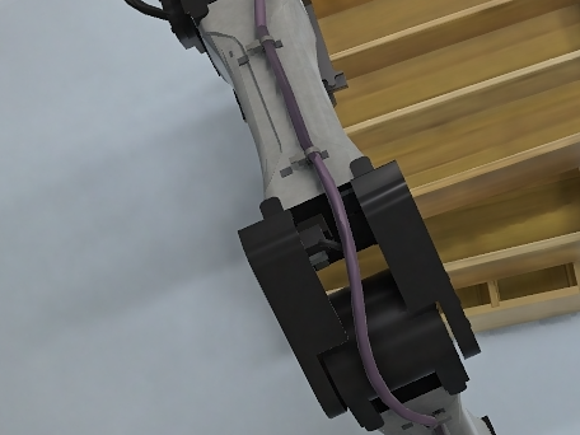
Prompt: please estimate depth for pixel 464,412
Response: ~89.8 cm

Prompt: How much deeper does pixel 524,78 sit in the image than pixel 349,219?
Response: ~35.7 cm

Prompt: Pixel 174,15 is less than 200 cm from camera, true?
Response: Yes

Prompt: camera to pixel 490,138 distance pls
Response: ~116.4 cm

Prompt: Tell me the distance from the viewpoint to pixel 370,54.
Response: ~119.1 cm

Prompt: What distance separates pixel 491,318 from the camera?
Response: ~119.9 cm

Prompt: what's the real distance pixel 524,78 to pixel 491,318
Response: ~19.4 cm

